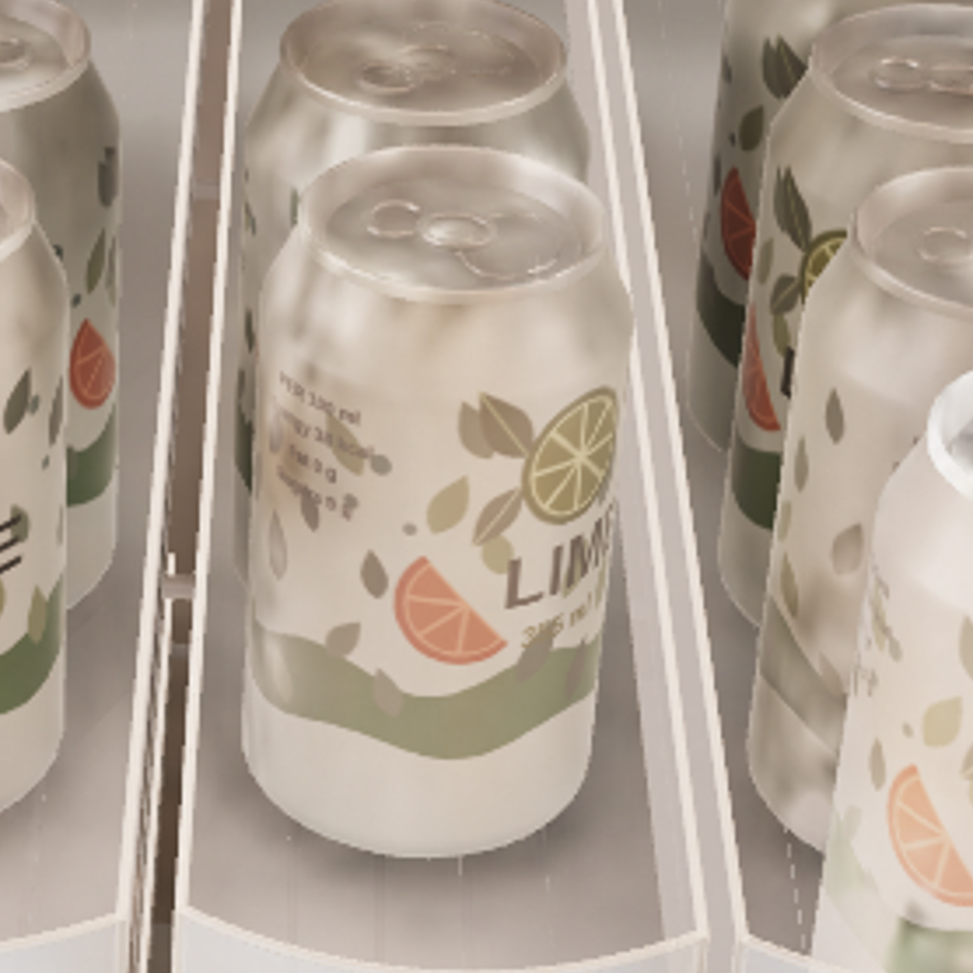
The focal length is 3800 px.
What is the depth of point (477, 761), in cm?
68.7
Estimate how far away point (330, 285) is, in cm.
65.1
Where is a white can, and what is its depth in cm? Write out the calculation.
Pixel: (498, 491)
Edges: (418, 856), (455, 143)
Span in pixels = √((455 - 418)² + (856 - 143)²) = 714 px
True span ≈ 13.0 cm
Depth = focal length × true span / span in pixels = 3800 × 13.0 / 714 = 69.2 cm
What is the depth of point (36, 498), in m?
0.679
